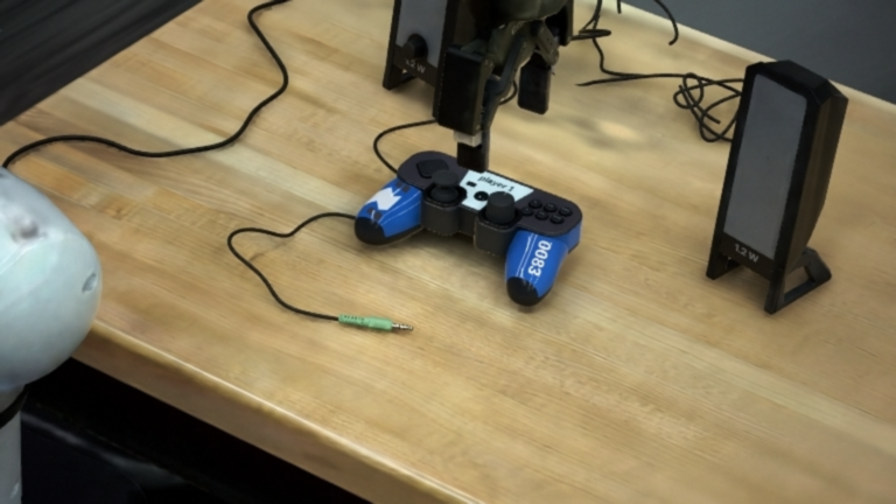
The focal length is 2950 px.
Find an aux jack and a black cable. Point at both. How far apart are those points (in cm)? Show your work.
Aux jack: pixel (382, 324), depth ≈ 199.2 cm
Black cable: pixel (29, 146), depth ≈ 215.8 cm
Gap across the image ≈ 29.0 cm
Depth gap = 215.8 - 199.2 = 16.6 cm
Straight-line distance = sqrt(gap across the image^2 + depth gap^2) = sqrt(29.0^2 + 16.6^2) = 33.4 cm
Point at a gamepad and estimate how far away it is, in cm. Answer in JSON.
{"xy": [386, 218], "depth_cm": 206.3}
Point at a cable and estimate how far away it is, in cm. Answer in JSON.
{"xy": [701, 85], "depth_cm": 223.2}
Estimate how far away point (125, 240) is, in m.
2.073
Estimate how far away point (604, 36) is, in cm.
233.0
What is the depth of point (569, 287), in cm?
204.8
